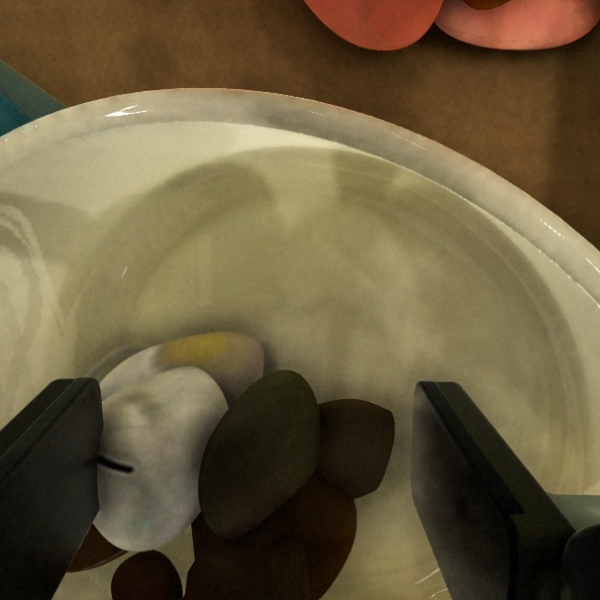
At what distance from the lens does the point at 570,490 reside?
0.347 feet

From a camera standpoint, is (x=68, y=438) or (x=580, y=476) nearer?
(x=68, y=438)

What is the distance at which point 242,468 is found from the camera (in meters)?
0.084

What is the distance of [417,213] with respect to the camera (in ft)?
0.346

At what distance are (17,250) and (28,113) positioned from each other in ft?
0.107

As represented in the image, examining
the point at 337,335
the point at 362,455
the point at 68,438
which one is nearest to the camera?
the point at 68,438

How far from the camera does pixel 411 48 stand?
0.106m

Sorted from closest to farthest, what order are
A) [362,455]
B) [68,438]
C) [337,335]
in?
[68,438]
[362,455]
[337,335]

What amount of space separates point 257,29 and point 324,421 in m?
0.081

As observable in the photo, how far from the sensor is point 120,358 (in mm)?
132

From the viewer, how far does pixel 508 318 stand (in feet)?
0.352

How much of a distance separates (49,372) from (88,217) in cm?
4.2

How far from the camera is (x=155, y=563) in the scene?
9.8 cm

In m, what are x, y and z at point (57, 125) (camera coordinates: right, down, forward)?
(-0.027, -0.019, 0.058)

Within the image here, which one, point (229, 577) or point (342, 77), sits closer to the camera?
point (229, 577)

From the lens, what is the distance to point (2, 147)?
0.061 m

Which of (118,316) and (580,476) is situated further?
(118,316)

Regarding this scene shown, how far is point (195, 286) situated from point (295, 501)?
0.053m

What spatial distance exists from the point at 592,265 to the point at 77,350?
112 millimetres

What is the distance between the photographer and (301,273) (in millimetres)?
116

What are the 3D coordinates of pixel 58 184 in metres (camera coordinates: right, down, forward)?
(-0.035, -0.017, 0.078)

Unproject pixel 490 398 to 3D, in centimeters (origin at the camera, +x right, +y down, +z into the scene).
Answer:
(4.0, 2.1, 11.3)

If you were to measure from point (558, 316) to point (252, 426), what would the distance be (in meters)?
0.058
